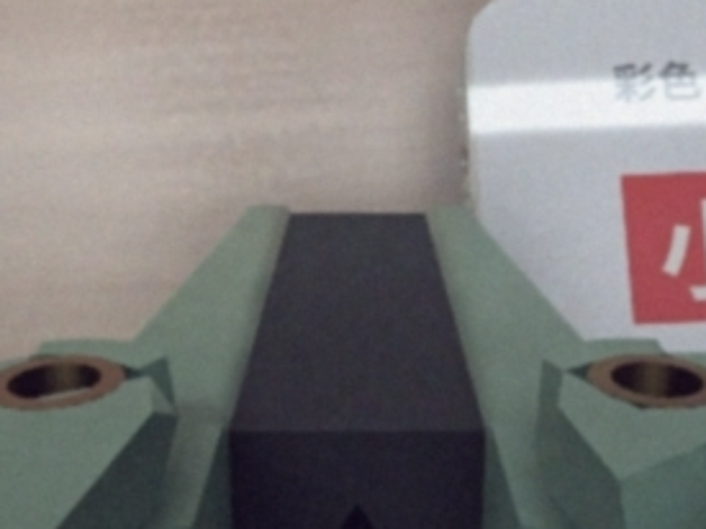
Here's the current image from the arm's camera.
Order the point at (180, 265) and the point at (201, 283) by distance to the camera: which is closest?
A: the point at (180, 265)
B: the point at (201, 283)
B
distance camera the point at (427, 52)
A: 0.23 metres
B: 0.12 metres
B
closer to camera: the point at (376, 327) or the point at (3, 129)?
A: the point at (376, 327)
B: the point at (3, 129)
A
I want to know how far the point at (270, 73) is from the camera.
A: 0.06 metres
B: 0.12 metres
B
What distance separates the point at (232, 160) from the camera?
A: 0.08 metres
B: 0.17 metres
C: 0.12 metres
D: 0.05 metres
C
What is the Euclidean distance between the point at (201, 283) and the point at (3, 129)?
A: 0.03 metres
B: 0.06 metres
B
